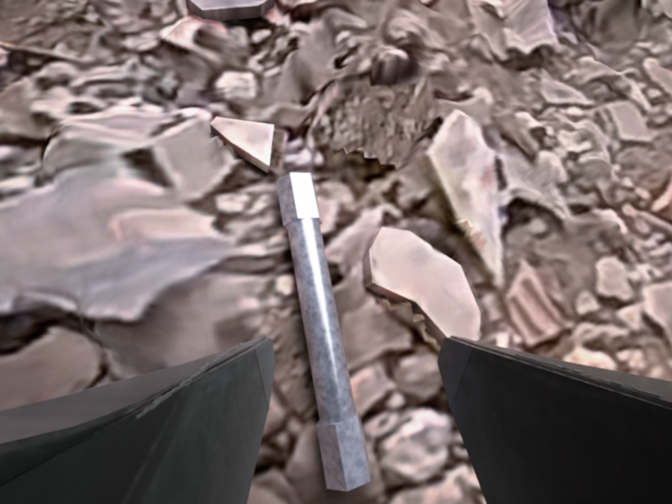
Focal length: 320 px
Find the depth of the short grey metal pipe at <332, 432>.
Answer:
about 120 mm
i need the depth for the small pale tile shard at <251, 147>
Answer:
about 154 mm
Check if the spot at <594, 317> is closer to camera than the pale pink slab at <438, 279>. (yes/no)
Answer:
no
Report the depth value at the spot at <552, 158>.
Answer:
about 208 mm
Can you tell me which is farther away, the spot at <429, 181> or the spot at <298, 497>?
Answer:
the spot at <429, 181>
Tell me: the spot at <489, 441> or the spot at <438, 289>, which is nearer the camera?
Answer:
the spot at <489, 441>
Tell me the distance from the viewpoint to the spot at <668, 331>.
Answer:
about 189 mm
